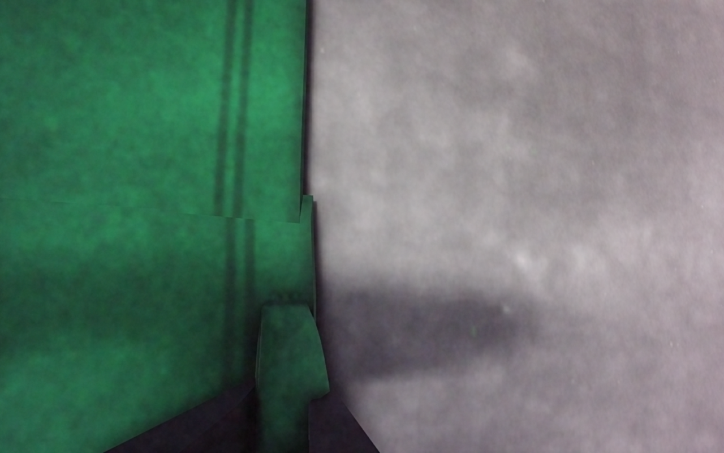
<question>Depth estimate for the spot at pixel 146,194, please.</question>
<answer>3 inches.</answer>
<question>Please tell me the depth of the spot at pixel 376,172 as seen from the camera.</question>
<answer>4 inches.</answer>
<question>how far away is the spot at pixel 272,285 from the camera in this shot</question>
<answer>3 inches.</answer>
<question>Depth to the spot at pixel 382,182, please.</question>
<answer>4 inches.</answer>
<question>How much extra distance from the camera does the spot at pixel 720,147 have compared with the spot at pixel 124,415?</question>
<answer>4 inches.</answer>
